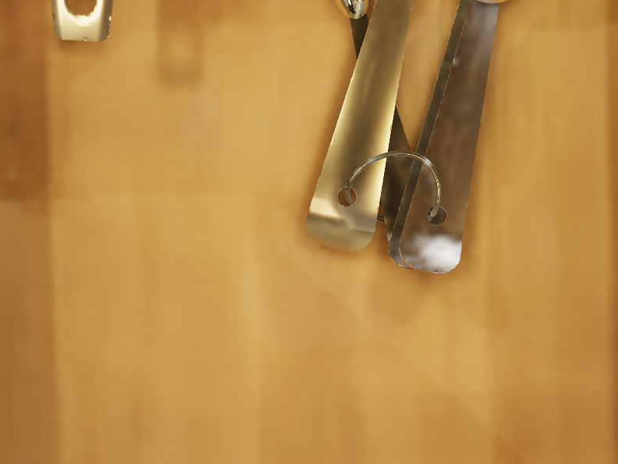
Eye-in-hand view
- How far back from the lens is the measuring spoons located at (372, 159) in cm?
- 20.8 cm.
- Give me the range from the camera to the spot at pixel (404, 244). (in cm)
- 20.9 cm.
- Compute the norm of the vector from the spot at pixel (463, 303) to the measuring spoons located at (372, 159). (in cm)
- 5.7 cm.
